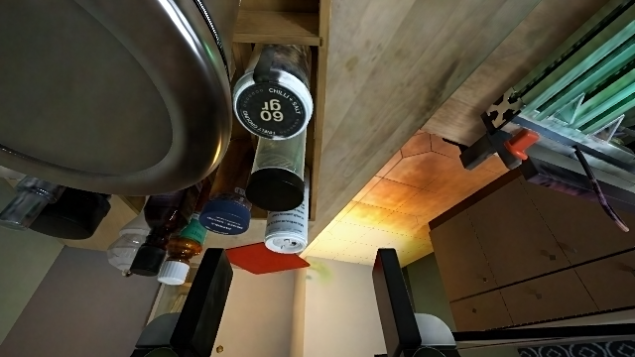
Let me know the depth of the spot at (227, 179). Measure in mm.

269 millimeters.

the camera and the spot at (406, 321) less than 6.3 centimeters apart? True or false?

False.

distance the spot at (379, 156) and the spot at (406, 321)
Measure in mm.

279 millimeters.

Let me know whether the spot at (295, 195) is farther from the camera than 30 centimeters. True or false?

False.

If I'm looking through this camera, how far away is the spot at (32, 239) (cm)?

51.0 centimeters.

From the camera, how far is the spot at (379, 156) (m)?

0.348 meters.

